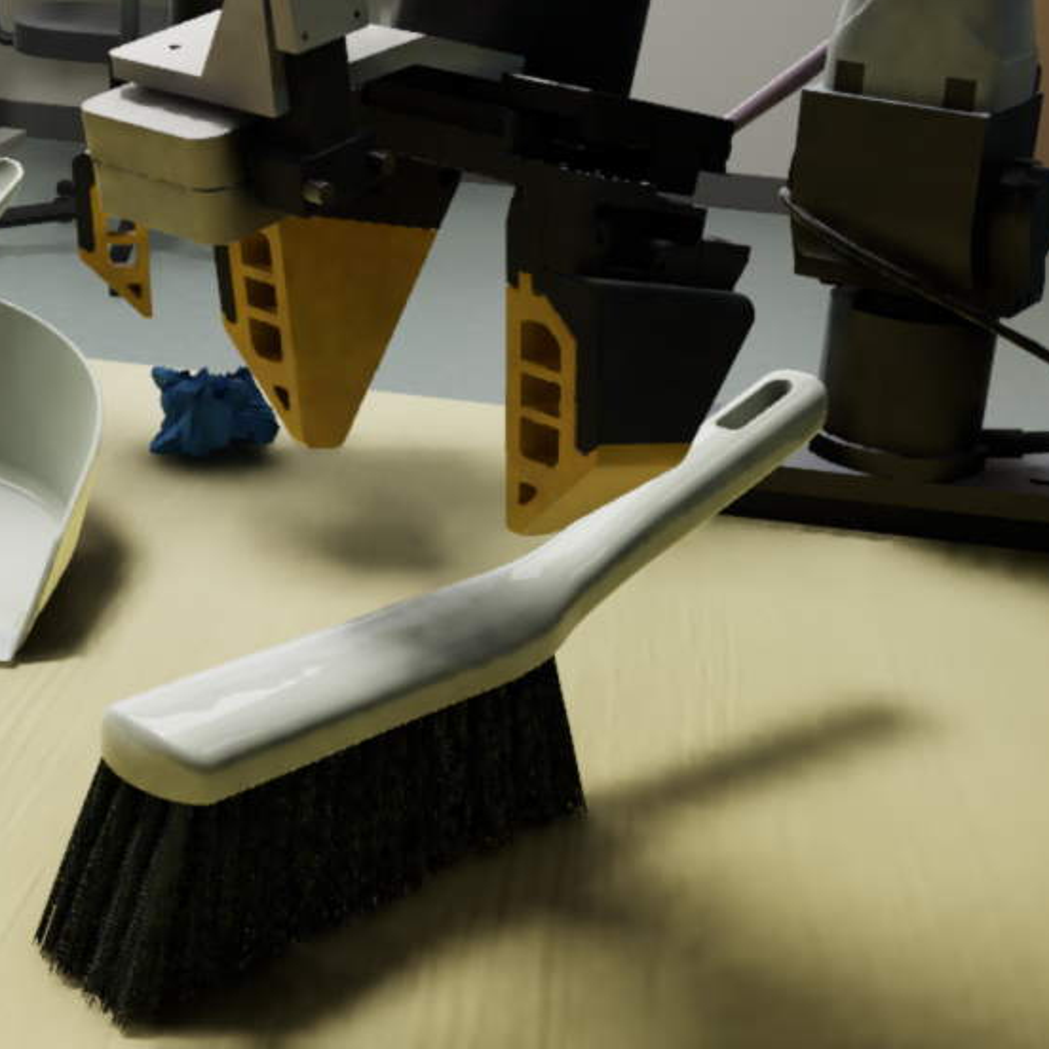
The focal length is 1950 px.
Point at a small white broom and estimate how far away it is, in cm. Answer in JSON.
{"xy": [287, 742], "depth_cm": 42.3}
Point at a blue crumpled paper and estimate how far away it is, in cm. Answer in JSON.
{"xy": [225, 413], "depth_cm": 73.9}
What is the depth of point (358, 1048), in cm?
40.9
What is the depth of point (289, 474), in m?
0.733
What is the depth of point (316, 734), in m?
0.429
